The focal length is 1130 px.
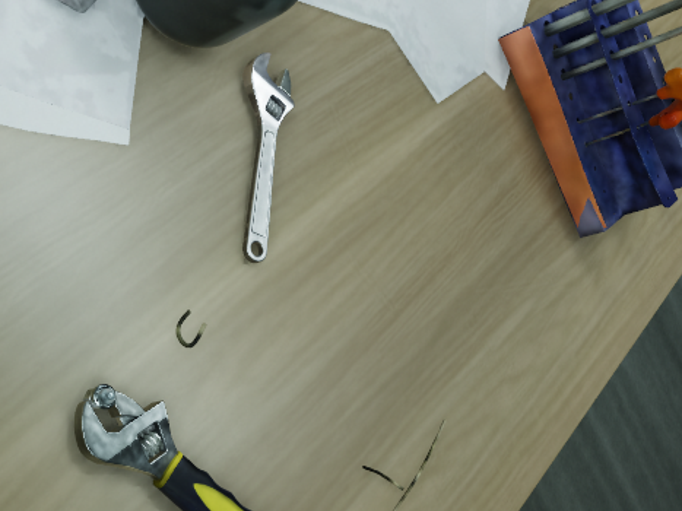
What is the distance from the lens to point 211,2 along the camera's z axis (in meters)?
0.669

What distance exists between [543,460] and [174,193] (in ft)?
1.298

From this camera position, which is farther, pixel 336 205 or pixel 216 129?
pixel 336 205

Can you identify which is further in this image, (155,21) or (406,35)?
(406,35)

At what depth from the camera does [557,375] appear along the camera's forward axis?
3.138 feet

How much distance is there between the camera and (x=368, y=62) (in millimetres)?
874

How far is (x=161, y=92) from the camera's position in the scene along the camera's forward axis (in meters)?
0.719

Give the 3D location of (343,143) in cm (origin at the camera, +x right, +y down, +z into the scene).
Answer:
(0.2, -8.2, 83.2)

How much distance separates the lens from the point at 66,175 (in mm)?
653

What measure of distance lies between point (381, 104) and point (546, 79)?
0.629 ft

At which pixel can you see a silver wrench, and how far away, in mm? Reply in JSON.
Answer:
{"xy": [269, 102], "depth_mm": 772}

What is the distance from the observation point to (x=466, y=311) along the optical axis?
0.890m

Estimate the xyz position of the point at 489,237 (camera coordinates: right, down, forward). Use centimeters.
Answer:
(12.2, -1.5, 93.4)

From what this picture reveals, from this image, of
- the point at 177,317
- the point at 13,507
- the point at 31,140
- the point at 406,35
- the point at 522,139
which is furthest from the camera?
the point at 522,139

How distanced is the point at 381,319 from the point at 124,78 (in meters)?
0.256

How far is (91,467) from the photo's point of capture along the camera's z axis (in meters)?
0.621

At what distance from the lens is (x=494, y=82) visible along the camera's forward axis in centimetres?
99.0

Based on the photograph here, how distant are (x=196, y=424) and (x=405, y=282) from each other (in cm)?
22.9
